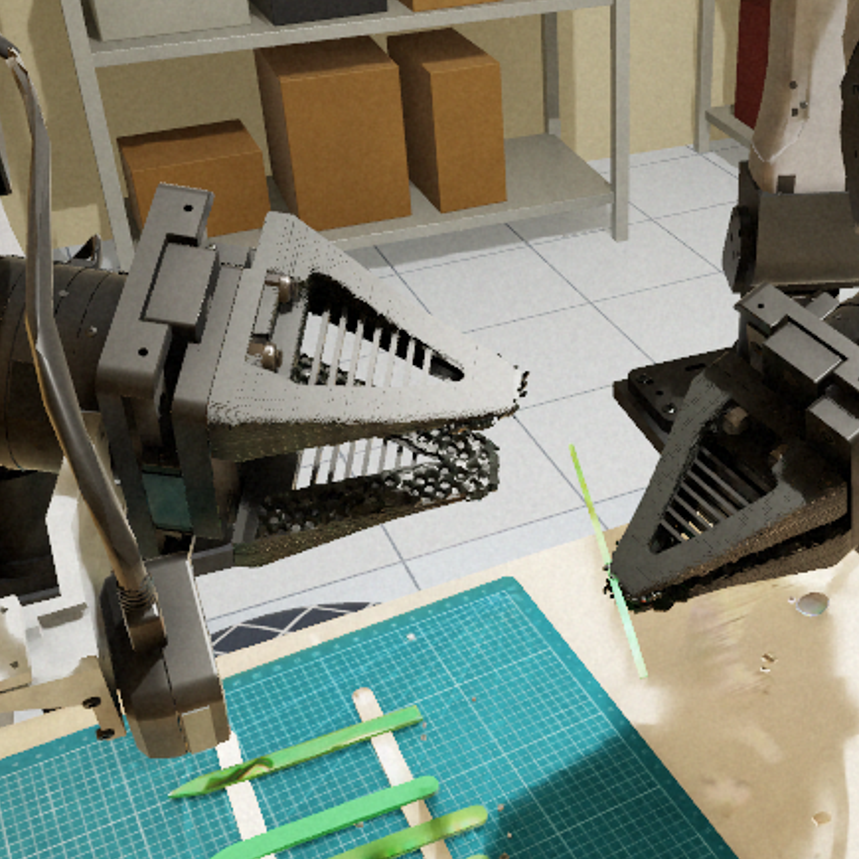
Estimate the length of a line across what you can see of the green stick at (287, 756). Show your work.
True size ≈ 11.2 cm
Opposite edges: (167, 797), (420, 712)
Size in pixels = √((420 - 167)² + (797 - 712)²) = 267 px
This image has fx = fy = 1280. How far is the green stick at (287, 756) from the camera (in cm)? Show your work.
Depth = focal length · true size / size in pixels = 1280 · 11.2 / 267 = 53.7 cm
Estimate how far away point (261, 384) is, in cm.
31.3
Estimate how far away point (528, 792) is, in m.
0.55
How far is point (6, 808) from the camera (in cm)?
54.4
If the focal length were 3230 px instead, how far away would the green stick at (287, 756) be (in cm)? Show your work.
Depth = focal length · true size / size in pixels = 3230 · 11.2 / 267 = 135.5 cm
